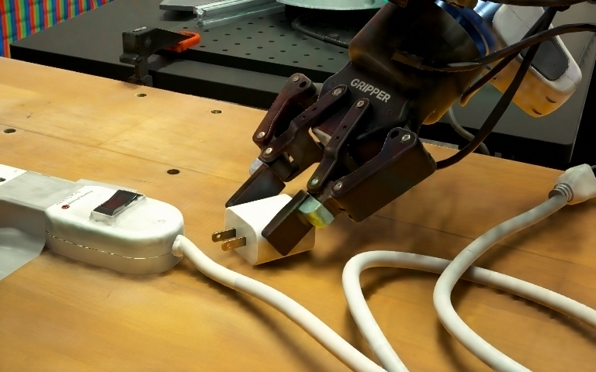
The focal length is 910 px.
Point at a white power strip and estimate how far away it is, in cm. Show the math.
Pixel: (123, 245)
Endpoints: (45, 211), (182, 246)
Span in pixels = √((182 − 45)² + (246 − 211)²) = 141 px
True span ≈ 8.8 cm
Depth = focal length × true span / span in pixels = 910 × 8.8 / 141 = 56.8 cm
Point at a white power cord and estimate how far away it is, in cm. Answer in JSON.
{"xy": [579, 179], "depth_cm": 63.1}
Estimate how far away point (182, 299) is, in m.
0.517
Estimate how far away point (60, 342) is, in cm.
47.6
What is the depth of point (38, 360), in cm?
46.1
